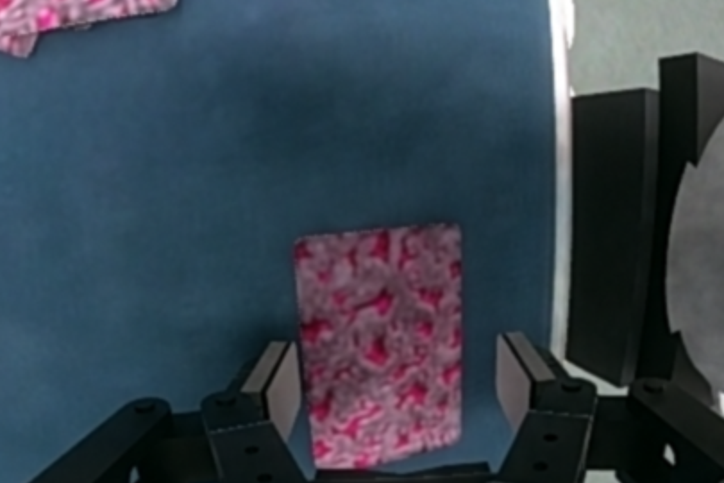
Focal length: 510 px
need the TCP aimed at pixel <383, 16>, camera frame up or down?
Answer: up
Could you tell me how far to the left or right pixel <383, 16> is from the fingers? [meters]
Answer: 0.004 m to the left
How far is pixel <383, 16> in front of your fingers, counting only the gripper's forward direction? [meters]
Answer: 0.019 m
